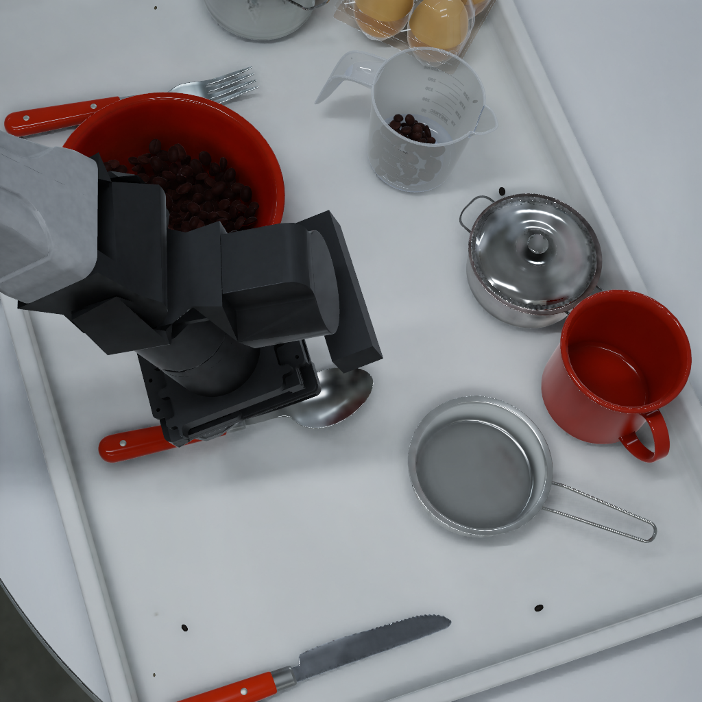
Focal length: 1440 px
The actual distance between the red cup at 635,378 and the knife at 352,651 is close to 0.293 meters.
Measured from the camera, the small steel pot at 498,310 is 1.044 meters away.
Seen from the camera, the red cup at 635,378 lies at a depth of 1.054 meters.
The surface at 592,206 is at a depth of 1.081 meters.
